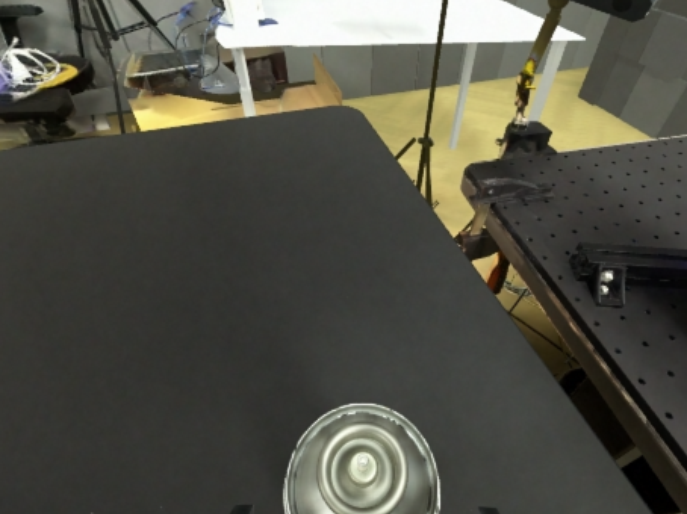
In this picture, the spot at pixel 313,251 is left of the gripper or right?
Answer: Left.
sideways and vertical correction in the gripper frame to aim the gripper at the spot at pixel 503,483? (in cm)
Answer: Right: 10.5 cm, down: 6.9 cm.
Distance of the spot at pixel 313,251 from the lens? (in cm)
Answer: 46.1 cm.
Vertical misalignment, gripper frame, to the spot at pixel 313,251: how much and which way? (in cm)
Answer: Up: 10.7 cm.
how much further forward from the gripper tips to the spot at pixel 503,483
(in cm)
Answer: 13.0 cm.
